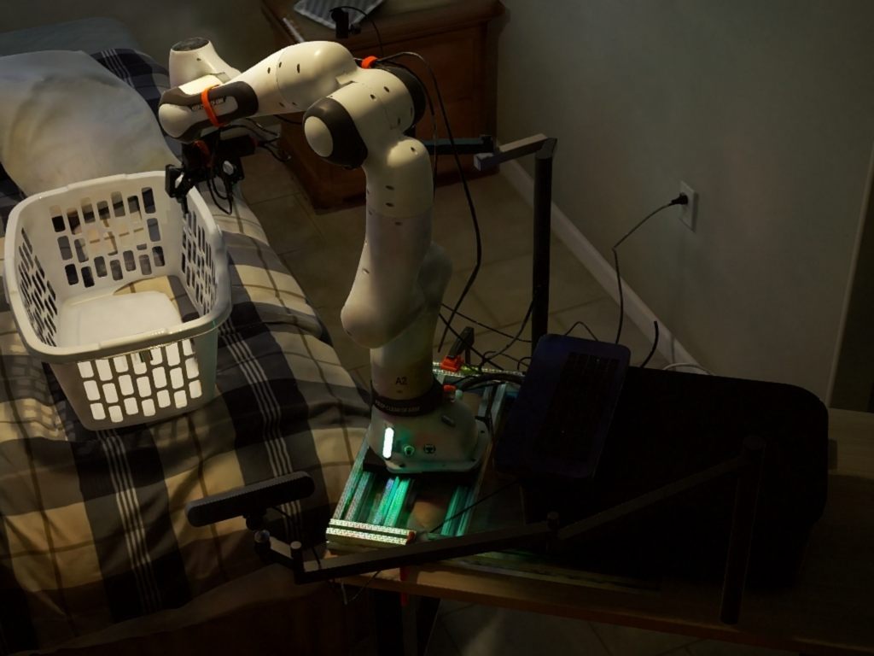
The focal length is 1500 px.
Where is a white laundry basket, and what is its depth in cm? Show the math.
Pixel: (111, 388)
Edges: (14, 321), (231, 278)
Size in the image = √((231 − 14)² + (321 − 278)²) = 221 px
True size ≈ 41.4 cm
Distance from the camera = focal length × true size ÷ size in the image = 1500 × 41.4 ÷ 221 = 281.0 cm
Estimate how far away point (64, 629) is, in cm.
289.9
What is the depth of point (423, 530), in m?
2.608
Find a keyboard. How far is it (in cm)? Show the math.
Pixel: (573, 391)
Edges: (517, 394), (610, 424)
Size in the image = √((610 − 517)² + (424 − 394)²) = 98 px
True size ≈ 17.4 cm
Distance from the camera = focal length × true size ÷ size in the image = 1500 × 17.4 ÷ 98 = 266.3 cm
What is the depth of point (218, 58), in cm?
270.3
